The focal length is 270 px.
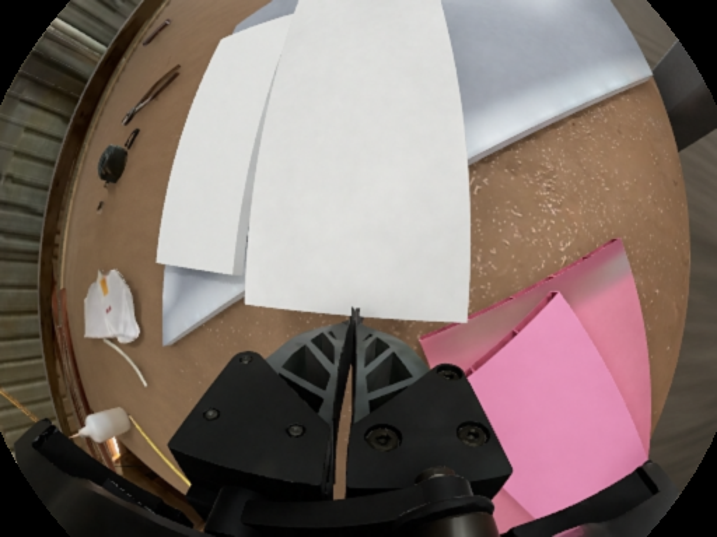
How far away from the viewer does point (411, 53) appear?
11.2 cm

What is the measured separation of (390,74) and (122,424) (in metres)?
0.63

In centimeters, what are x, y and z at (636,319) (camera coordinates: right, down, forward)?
(24.7, 4.5, 14.7)

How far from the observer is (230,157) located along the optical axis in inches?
9.17

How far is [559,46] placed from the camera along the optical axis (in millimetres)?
165

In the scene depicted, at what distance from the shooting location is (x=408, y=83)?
0.11 metres

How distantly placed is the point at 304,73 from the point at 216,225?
0.541 ft

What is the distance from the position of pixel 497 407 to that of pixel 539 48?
0.35 metres

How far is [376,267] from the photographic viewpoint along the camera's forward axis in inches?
4.42

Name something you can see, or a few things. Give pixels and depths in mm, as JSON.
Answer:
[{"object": "white paper", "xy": [108, 309], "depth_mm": 336}, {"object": "long red brown stick", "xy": [63, 295], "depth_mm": 420}, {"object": "long white slab", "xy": [381, 151], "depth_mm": 114}, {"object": "white glue bottle", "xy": [104, 427], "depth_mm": 267}, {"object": "metal pliers", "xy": [128, 119], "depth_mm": 356}]

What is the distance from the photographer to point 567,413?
0.15 meters

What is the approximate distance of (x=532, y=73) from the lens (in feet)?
0.58

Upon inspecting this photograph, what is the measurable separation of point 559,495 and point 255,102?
19.42 inches

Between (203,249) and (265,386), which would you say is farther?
(203,249)

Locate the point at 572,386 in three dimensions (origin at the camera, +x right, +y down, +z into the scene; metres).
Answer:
(0.165, 0.091, 0.150)

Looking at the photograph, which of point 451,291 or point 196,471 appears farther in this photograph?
point 451,291

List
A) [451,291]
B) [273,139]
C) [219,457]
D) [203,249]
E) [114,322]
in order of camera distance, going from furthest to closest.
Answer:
[114,322] > [203,249] > [273,139] > [451,291] > [219,457]

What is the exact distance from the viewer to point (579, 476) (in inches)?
5.34
